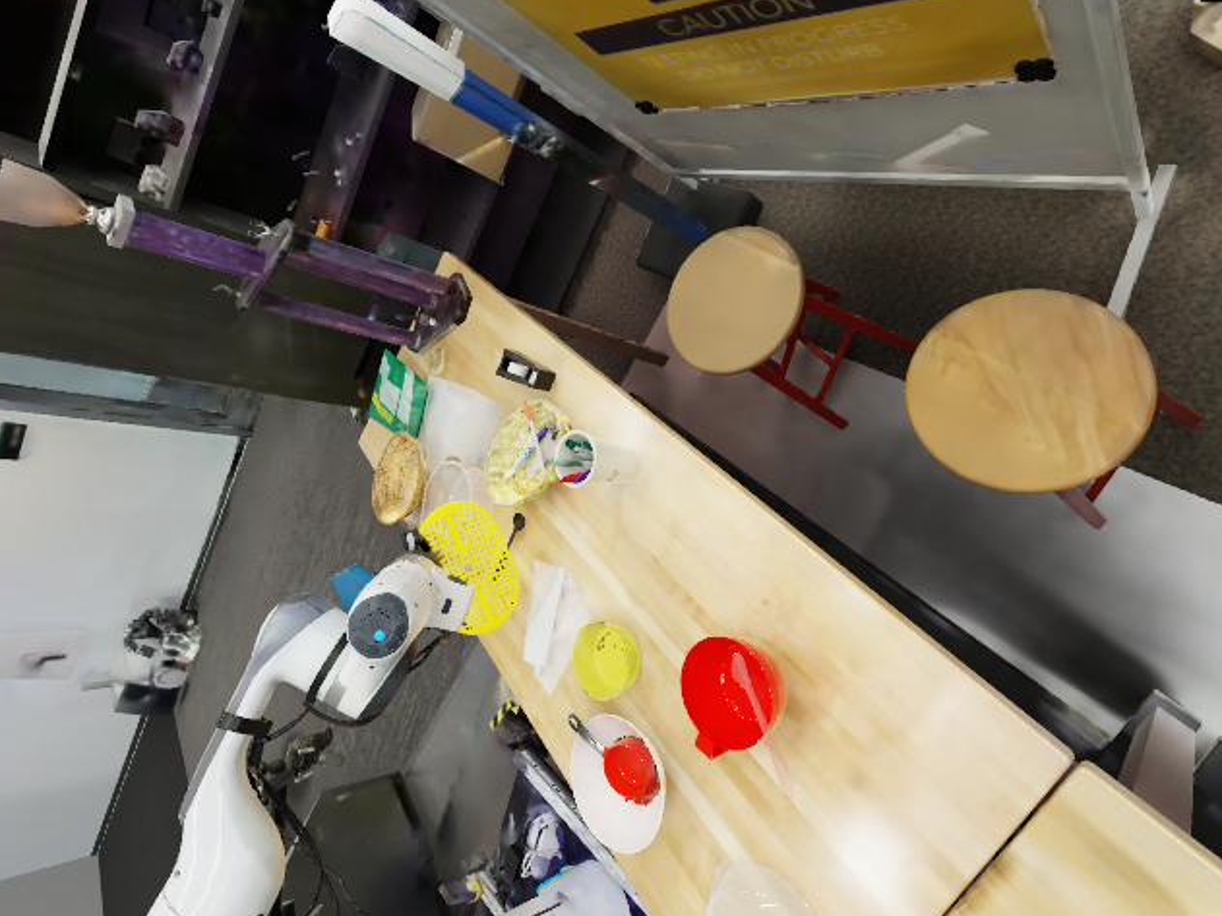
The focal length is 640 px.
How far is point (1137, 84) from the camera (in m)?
1.48
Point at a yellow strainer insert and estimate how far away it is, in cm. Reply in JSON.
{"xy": [442, 514], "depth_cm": 109.8}
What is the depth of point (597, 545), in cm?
113.4
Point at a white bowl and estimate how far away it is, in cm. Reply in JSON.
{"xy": [611, 829], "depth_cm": 94.3}
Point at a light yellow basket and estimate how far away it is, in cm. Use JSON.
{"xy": [552, 475], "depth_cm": 118.1}
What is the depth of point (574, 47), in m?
1.45
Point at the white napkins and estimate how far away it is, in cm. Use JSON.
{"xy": [566, 620], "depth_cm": 114.1}
